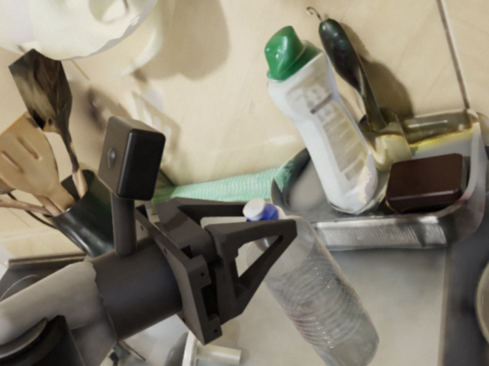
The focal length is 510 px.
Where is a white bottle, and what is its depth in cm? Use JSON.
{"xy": [355, 182], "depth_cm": 55.0}
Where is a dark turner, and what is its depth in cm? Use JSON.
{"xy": [32, 81], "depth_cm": 56.7}
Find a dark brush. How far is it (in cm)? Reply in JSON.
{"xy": [340, 60], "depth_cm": 54.5}
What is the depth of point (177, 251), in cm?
31.3
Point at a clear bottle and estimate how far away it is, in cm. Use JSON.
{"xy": [338, 344], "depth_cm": 45.0}
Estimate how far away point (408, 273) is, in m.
0.554
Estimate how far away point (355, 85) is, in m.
0.561
